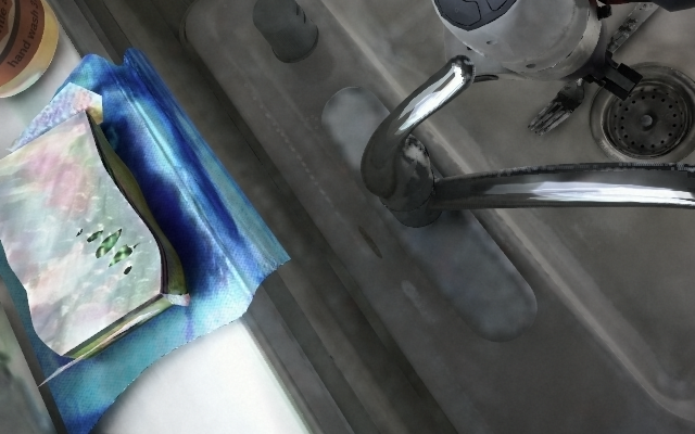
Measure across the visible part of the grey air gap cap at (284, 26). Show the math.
Physical size ≈ 4.1 cm
Opposite edges: (266, 39), (304, 13)
Apparent size = sqrt((304 - 266)^2 + (39 - 13)^2) = 46 px
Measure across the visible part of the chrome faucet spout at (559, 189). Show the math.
Physical size ≈ 2.7 cm
Opposite edges: (559, 163), (560, 206)
Apparent size = sqrt((560 - 559)^2 + (206 - 163)^2) = 43 px
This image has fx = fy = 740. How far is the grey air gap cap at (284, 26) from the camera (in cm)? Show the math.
Distance = focal length * physical size / apparent size = 740 * 4.1 / 46 = 66.0 cm
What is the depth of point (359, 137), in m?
0.62
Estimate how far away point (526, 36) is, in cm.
49.2
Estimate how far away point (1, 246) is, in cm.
39.1
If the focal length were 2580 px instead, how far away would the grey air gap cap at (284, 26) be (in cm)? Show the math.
Distance = focal length * physical size / apparent size = 2580 * 4.1 / 46 = 230.0 cm
